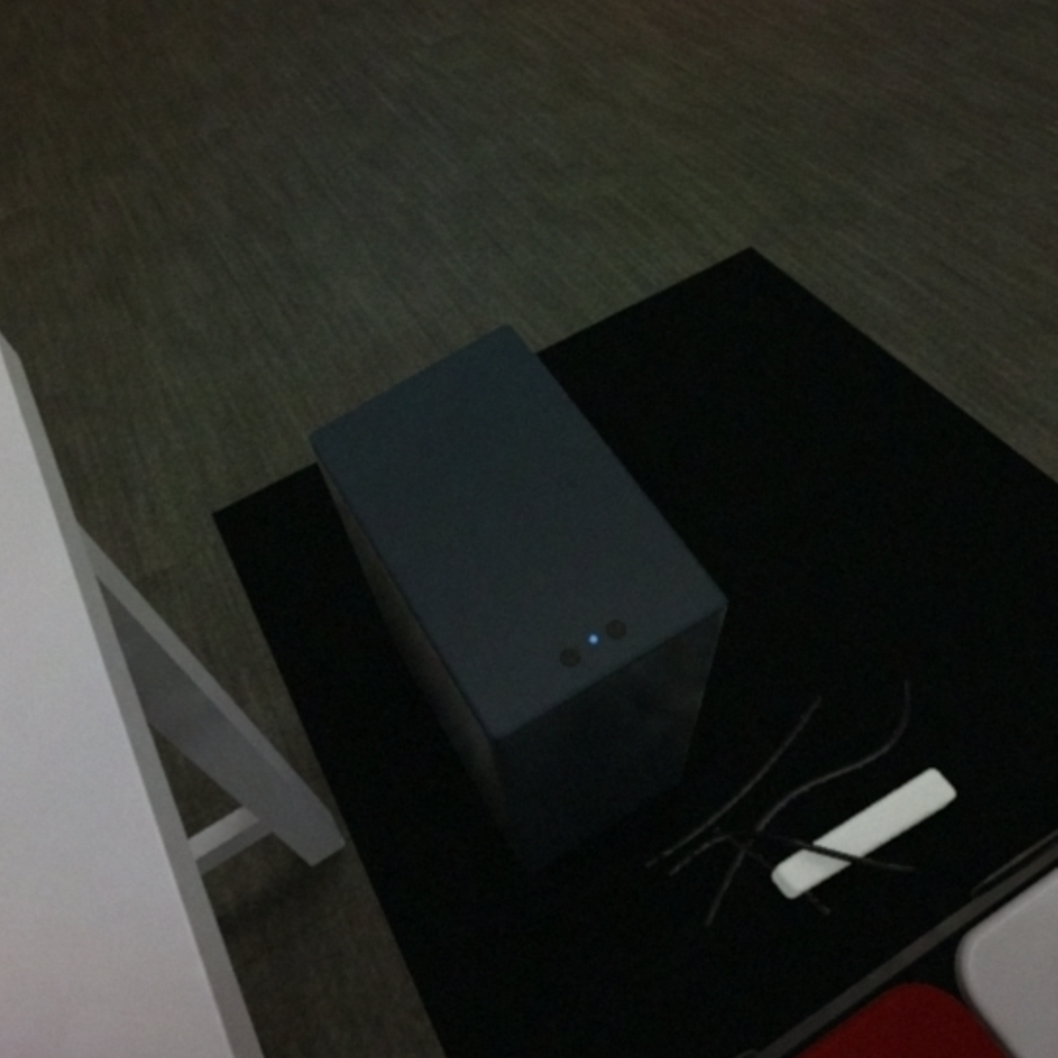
- depth to the power strip at pixel (x=905, y=801) (mm): 844
- distance between the power strip at pixel (x=905, y=801) and the computer tower at pixel (x=524, y=497) (mm): 527
- lens-to-computer tower distance (mm): 673
